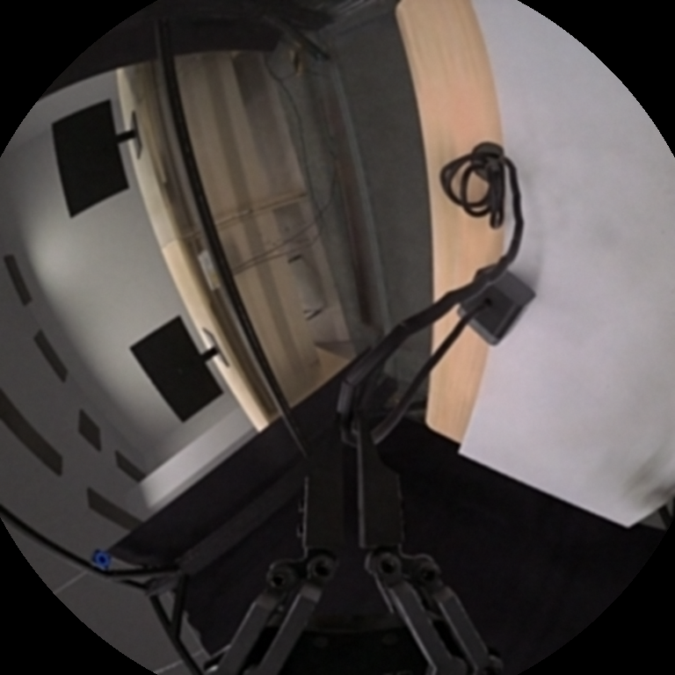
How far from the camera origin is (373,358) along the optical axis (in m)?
0.101

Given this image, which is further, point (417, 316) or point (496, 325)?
point (496, 325)

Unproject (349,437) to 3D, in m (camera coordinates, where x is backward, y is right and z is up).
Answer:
(-0.118, 0.006, -0.047)

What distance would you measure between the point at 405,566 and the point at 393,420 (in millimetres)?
103

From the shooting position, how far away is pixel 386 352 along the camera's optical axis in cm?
10.1

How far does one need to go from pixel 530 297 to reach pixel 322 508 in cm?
26.1

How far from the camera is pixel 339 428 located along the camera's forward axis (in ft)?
0.336

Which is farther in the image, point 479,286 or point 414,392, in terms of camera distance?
point 414,392

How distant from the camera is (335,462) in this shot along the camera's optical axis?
88 mm

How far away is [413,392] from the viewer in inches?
7.03

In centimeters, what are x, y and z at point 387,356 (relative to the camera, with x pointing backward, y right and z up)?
(-10.1, 1.9, -0.7)

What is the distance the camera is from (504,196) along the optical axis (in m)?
0.225

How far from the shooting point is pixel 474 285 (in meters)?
0.114

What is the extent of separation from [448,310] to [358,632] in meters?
0.125

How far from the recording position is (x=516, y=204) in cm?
15.5

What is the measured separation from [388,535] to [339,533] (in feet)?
0.052

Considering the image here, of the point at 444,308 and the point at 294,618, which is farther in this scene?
the point at 444,308
